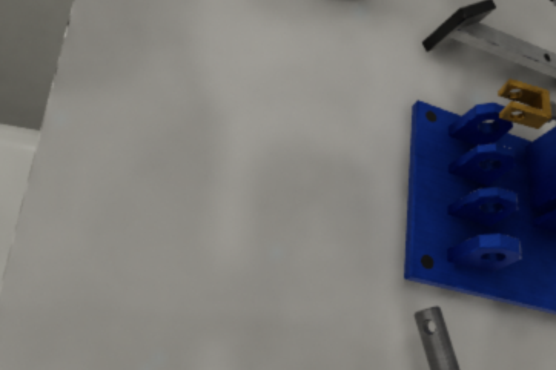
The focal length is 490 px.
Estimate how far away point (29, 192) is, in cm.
20.9
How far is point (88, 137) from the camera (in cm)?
22.8
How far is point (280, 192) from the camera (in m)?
0.256
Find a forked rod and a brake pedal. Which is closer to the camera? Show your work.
Forked rod: pixel (536, 95), depth ≈ 25.7 cm
Brake pedal: pixel (529, 56), depth ≈ 35.3 cm
Compare the depths: 25.7 < 35.3
Closer to the camera: forked rod
